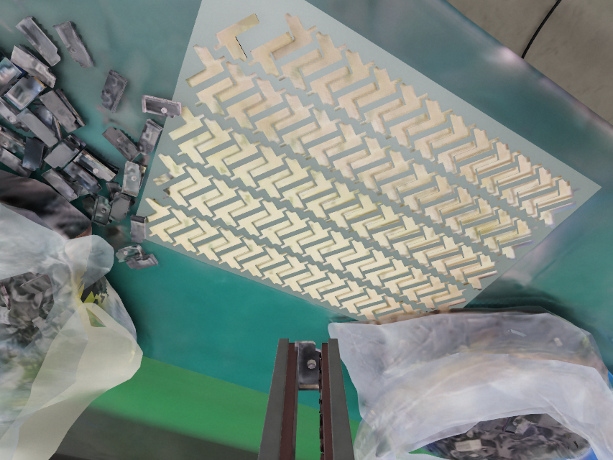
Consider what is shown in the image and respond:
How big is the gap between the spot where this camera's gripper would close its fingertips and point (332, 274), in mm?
144

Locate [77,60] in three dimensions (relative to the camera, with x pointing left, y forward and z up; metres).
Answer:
(0.117, 0.194, 0.087)

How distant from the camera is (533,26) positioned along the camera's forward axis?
806 millimetres

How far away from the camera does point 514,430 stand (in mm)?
286

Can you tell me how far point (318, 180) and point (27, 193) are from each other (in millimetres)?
168

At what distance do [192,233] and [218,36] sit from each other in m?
0.13

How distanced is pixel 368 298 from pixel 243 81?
17.9 cm

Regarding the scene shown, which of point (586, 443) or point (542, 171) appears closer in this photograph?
point (542, 171)

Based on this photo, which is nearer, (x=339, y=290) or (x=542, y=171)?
(x=542, y=171)

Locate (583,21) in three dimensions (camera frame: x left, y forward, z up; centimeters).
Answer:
(-60.0, 79.8, 45.0)

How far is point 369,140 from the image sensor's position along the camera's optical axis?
21.4cm

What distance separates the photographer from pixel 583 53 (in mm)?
834

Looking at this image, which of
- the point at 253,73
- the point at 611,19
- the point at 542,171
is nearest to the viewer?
the point at 253,73

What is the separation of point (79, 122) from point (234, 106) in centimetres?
8.6

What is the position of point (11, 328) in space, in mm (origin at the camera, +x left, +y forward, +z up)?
(189, 245, -63)

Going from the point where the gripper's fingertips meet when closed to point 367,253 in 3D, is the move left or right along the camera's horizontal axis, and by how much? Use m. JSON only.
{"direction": "right", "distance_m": 0.042}

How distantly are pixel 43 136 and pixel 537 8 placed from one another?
3.133 feet

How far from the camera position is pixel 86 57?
19.2 centimetres

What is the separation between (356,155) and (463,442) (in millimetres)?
254

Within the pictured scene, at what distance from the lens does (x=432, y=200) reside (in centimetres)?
23.6

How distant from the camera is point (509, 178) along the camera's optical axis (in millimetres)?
225

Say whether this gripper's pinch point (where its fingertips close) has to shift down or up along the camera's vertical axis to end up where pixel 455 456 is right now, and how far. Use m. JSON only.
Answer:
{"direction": "down", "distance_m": 0.150}

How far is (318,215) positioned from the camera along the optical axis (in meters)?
0.24

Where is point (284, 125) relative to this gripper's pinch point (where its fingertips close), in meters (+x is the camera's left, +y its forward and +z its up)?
(0.013, 0.077, 0.106)

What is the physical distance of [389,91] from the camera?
0.649 ft

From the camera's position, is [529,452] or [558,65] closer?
[529,452]

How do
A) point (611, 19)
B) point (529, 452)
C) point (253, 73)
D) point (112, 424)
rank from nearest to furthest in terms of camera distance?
point (253, 73)
point (529, 452)
point (112, 424)
point (611, 19)
